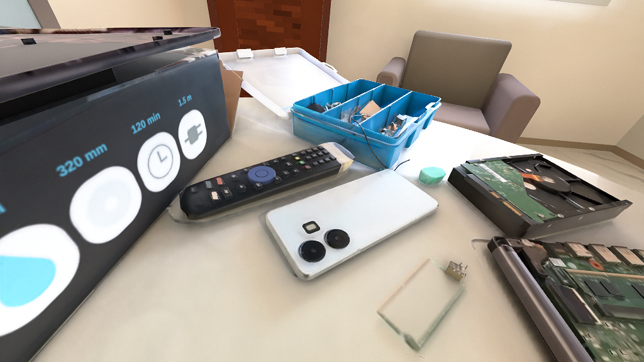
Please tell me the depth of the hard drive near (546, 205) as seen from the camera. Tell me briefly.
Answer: Somewhere near 243 millimeters.
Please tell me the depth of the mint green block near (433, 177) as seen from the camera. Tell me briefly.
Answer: Somewhere near 279 millimeters.
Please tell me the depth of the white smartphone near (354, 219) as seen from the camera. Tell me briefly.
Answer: Somewhere near 219 millimeters.
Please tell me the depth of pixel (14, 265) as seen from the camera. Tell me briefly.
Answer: Somewhere near 116 millimeters.
